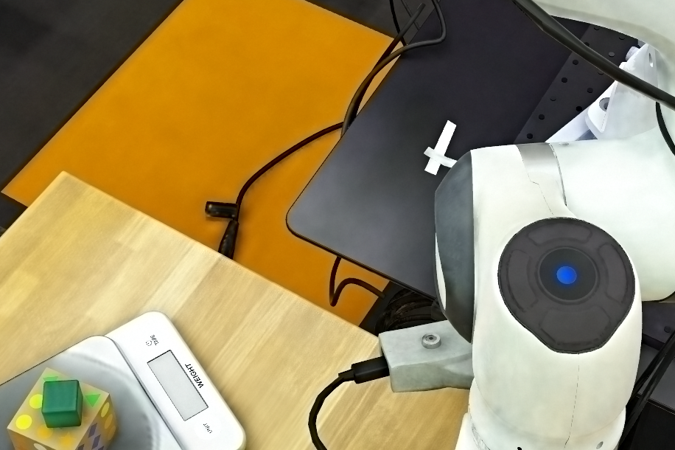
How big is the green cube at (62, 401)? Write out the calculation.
Real size: about 3.4 cm
Endpoints: (62, 380), (62, 427)
Apparent size = 427 - 380 = 47 px
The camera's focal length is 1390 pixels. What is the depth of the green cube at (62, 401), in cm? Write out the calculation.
Depth = focal length * real size / apparent size = 1390 * 3.4 / 47 = 100.6 cm
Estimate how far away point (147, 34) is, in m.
2.391
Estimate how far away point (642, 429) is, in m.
1.278
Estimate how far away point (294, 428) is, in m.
1.109
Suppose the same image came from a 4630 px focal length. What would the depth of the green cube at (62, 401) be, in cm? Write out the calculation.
Depth = focal length * real size / apparent size = 4630 * 3.4 / 47 = 334.9 cm
